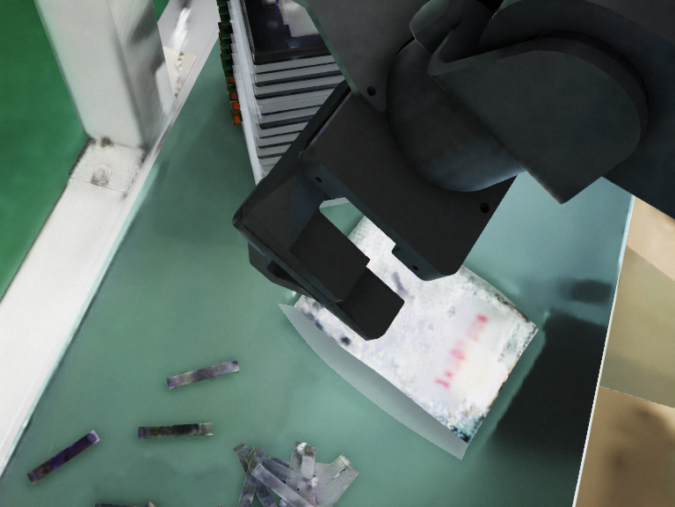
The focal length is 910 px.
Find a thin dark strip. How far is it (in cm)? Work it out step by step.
Position in the image: (142, 435)
Opposite edges: (138, 432), (212, 428)
Size in pixels = sqrt((212 - 138)**2 + (432 - 428)**2) = 74 px
Physical size ~ 4.3 cm
Distance = focal length * physical size / size in pixels = 910 * 4.3 / 74 = 52.9 cm
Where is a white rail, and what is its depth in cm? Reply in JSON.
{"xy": [48, 319], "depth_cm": 56.7}
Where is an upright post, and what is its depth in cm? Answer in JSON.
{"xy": [129, 104], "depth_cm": 58.1}
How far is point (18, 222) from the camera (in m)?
0.607
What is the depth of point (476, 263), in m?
0.594
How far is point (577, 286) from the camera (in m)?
0.587
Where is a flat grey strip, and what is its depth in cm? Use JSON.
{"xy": [285, 495], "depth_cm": 50.6}
